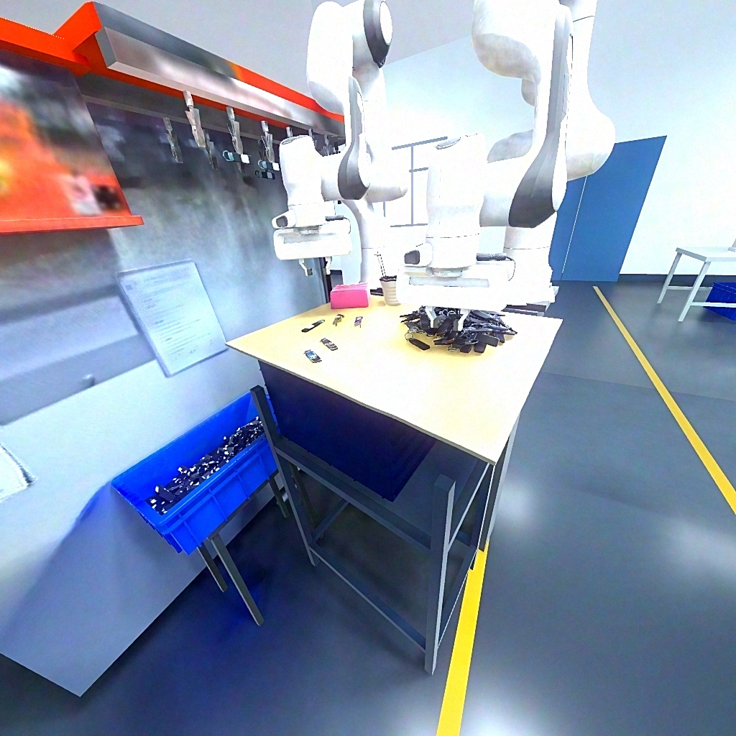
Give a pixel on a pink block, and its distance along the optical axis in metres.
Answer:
(348,296), 0.872 metres

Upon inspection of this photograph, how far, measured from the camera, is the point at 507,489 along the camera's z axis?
1590 mm

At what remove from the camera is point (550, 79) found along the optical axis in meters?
0.374

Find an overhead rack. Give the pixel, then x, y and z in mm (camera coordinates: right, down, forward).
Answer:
(102, 34), at (-431, -541, 451)

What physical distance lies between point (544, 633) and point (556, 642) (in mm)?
39

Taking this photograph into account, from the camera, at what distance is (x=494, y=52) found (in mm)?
407

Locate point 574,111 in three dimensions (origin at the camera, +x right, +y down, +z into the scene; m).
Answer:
(0.405, -0.504, 0.545)

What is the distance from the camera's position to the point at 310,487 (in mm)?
1697

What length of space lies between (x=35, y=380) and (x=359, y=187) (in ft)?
2.963

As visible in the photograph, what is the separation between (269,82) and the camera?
2.363ft

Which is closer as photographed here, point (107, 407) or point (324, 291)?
point (107, 407)

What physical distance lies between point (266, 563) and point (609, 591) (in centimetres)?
149.6

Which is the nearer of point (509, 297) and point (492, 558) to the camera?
point (509, 297)

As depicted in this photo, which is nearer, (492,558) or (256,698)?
(256,698)

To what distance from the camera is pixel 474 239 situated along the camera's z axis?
0.440 meters

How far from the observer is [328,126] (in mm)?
918

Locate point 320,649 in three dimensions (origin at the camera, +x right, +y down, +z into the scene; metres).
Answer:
(-0.179, 1.067, 1.054)

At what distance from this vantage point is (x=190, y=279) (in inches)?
35.94

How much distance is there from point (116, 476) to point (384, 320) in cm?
93.4
